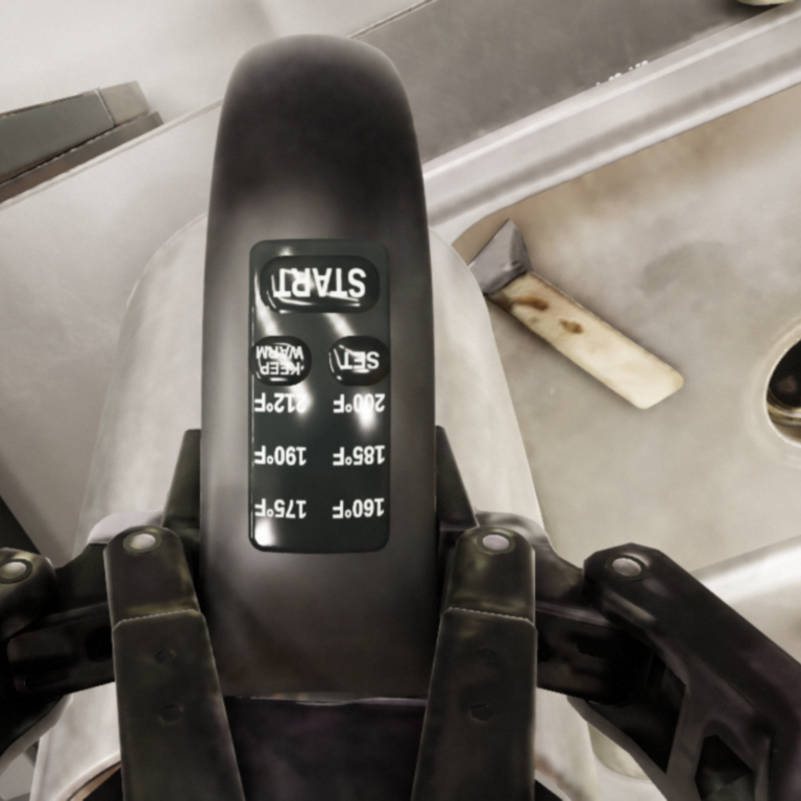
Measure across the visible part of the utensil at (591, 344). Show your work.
True size ≈ 15.0 cm
Edge pixels: (484, 246), (656, 403)
Size in the image = √((656 - 484)² + (403 - 246)²) = 233 px
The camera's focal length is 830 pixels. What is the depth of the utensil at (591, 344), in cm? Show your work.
Distance = focal length · true size / size in the image = 830 · 15.0 / 233 = 53.4 cm
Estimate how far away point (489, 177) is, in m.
0.347
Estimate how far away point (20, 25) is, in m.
1.119
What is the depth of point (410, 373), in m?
0.131
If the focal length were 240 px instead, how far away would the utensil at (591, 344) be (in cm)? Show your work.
Distance = focal length · true size / size in the image = 240 · 15.0 / 233 = 15.5 cm
